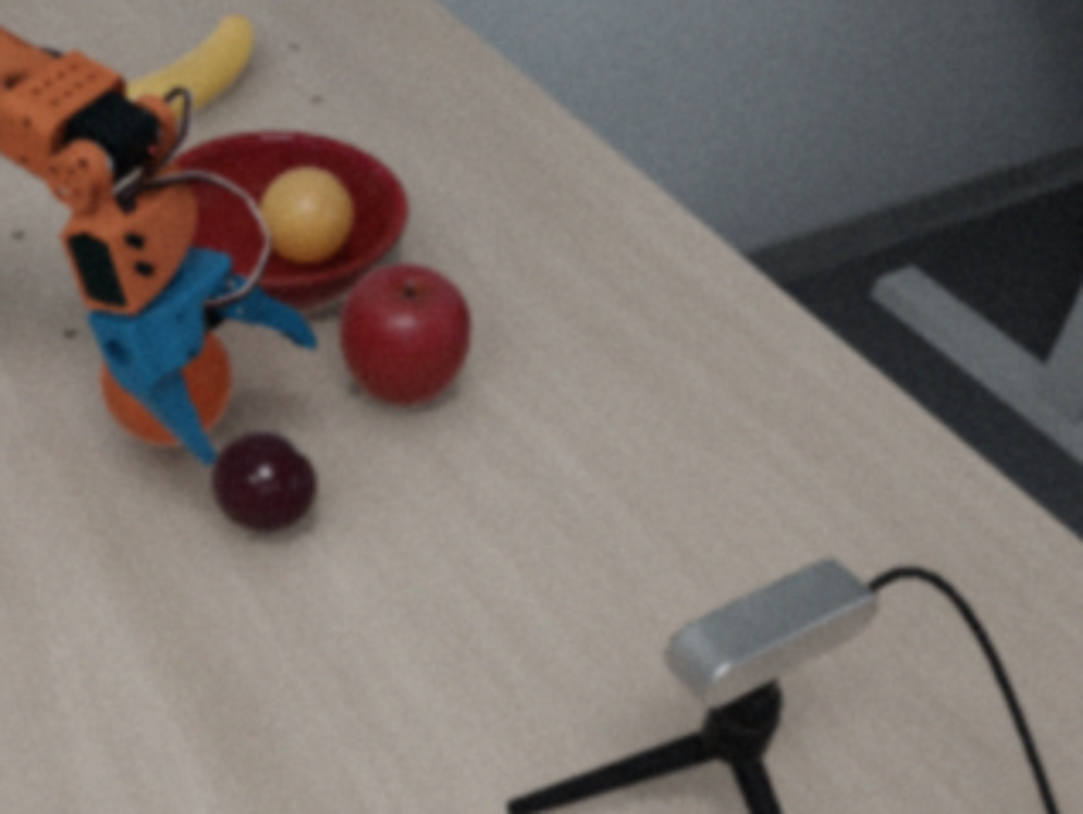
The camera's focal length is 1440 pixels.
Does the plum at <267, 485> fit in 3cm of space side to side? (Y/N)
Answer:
N
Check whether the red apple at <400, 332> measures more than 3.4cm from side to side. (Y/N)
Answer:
Y
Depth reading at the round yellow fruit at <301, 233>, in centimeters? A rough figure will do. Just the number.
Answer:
89
